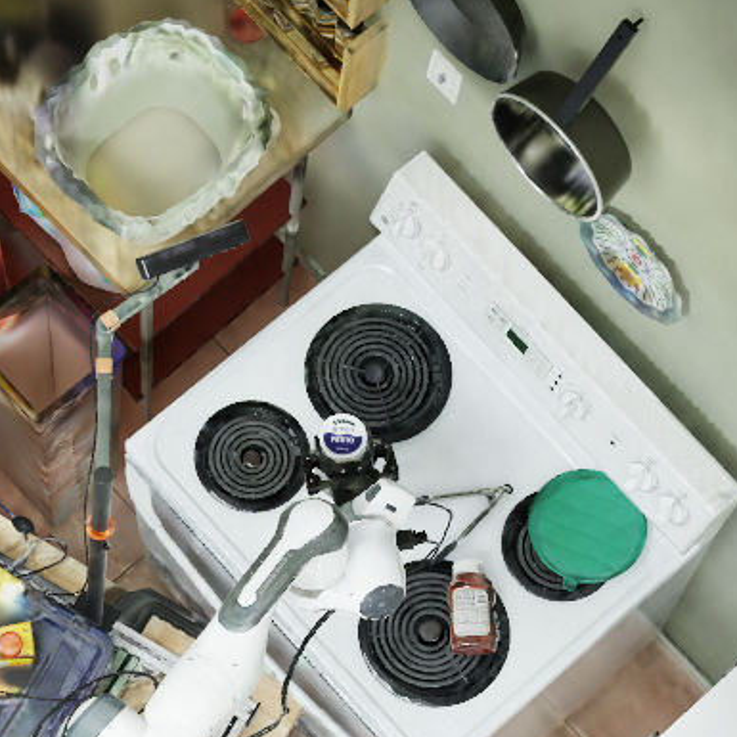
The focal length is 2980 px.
Seen from the camera, the green pot holder at (565, 533) lies at a depth of 4.86 m.
The large container at (154, 173) sits 5.03 m from the camera.
The photo places the surface at (25, 138) at a depth of 5.04 m.
Comparing the surface at (437, 661) and the surface at (714, 46), the more distant object is the surface at (437, 661).
Between the surface at (676, 649) and the surface at (301, 663), the one closer to the camera is the surface at (301, 663).
